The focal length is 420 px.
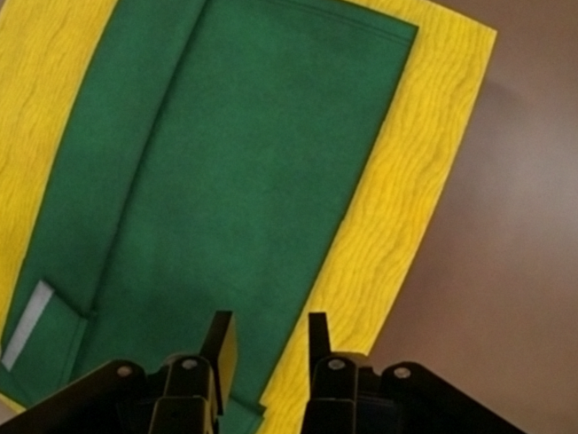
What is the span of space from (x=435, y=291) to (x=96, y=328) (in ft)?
0.913

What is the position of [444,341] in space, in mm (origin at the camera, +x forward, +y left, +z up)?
(340, -135, -107)

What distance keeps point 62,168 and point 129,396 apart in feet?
0.818

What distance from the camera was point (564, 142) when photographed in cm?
32.3

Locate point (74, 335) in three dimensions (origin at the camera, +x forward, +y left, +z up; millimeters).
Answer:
(291, 167, -92)

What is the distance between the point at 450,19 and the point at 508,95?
106mm

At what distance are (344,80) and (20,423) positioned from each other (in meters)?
0.259

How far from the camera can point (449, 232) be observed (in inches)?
13.34

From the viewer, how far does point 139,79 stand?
0.935ft

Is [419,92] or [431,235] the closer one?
[419,92]

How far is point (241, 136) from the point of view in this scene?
0.281 meters

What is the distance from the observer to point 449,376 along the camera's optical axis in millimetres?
340

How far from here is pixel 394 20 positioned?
266 mm

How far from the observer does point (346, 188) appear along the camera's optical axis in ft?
0.895

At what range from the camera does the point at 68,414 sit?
0.086 meters

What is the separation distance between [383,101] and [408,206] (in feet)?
0.233

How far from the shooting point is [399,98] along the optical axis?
0.891 ft

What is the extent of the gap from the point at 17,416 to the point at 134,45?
0.275 m

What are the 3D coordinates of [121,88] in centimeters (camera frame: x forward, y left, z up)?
(28.7, 12.3, 9.5)

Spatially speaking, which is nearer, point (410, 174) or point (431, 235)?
point (410, 174)

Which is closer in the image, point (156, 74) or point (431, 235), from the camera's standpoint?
point (156, 74)
